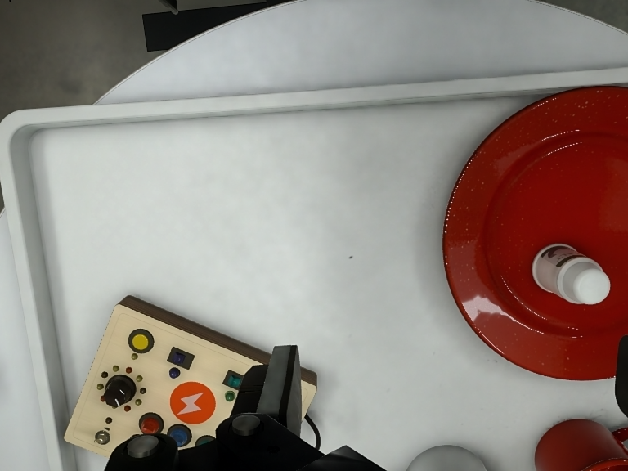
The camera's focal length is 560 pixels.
In this picture, how far from the camera is the shaker at (588, 288)? Answer: 17.3 in
Of the two, the spot at (175, 16) and the spot at (4, 370), which one is farther back? Answer: the spot at (175, 16)
Does the spot at (359, 460) fall at a range of less than 6.5 in from the camera? (yes/no) Answer: yes
For the log: distance between the shaker at (588, 288) and the spot at (543, 36)? Answer: 8.5 in
Which one is more in the foreground, the spot at (3, 47) or the spot at (260, 432)? Answer: the spot at (260, 432)
